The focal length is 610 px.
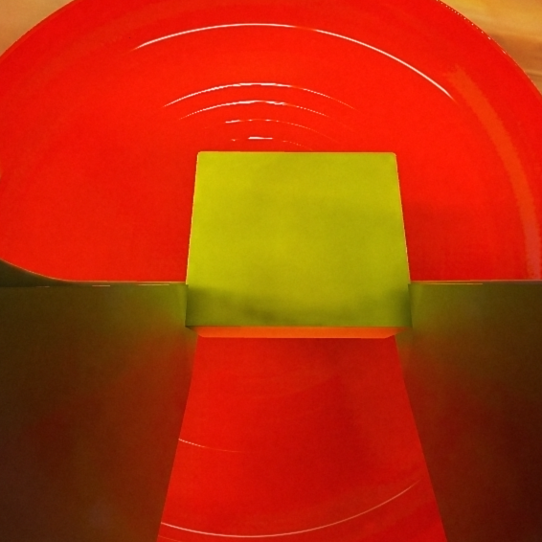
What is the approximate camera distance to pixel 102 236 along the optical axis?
7.11 inches

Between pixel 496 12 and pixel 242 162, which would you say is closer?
pixel 242 162

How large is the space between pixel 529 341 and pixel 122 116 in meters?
0.162

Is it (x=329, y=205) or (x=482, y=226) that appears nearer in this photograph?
(x=329, y=205)

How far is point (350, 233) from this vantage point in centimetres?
11.4

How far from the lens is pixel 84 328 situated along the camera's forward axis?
0.058m

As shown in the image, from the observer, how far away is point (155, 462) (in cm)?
8.8

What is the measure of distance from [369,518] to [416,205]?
89 mm

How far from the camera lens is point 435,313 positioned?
0.298 feet

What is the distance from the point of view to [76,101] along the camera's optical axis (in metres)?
0.195

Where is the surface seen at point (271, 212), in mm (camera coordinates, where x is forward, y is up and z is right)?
(116, 11, 0)

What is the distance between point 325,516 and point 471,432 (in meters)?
0.093

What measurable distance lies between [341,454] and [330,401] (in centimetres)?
1.4

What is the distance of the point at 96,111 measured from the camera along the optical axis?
0.639 feet

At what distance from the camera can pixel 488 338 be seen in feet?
0.230

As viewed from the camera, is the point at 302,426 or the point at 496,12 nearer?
the point at 302,426

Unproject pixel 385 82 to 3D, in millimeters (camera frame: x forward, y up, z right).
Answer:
(196, 61, 37)

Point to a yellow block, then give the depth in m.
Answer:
(267, 229), 0.114 m
